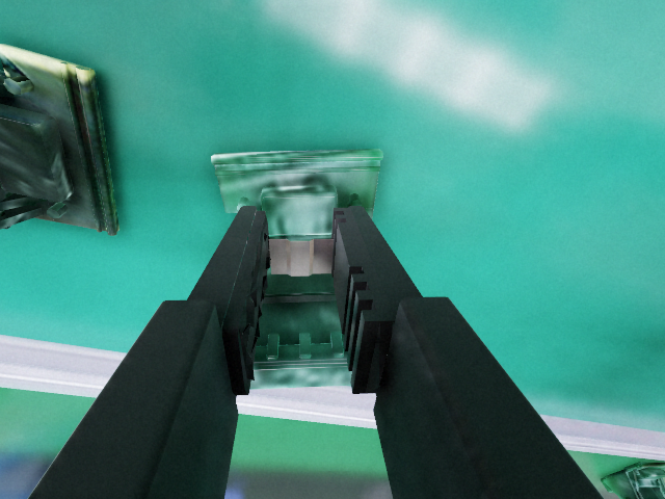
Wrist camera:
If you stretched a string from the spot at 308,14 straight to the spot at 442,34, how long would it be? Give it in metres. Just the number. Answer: 0.037
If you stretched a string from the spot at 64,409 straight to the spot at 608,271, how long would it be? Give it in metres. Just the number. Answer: 0.347
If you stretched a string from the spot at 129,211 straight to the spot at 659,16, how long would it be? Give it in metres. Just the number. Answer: 0.173
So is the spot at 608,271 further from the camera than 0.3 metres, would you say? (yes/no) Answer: No
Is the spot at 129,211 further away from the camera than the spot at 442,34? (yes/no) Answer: Yes
